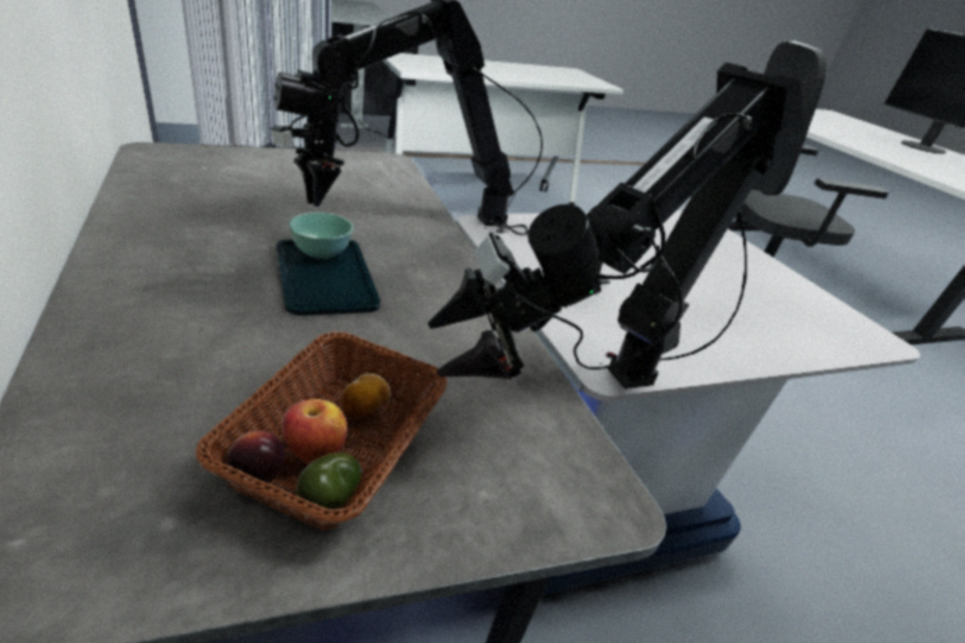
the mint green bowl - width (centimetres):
10.8
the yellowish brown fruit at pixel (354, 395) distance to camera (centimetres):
70.6
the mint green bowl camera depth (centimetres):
102.8
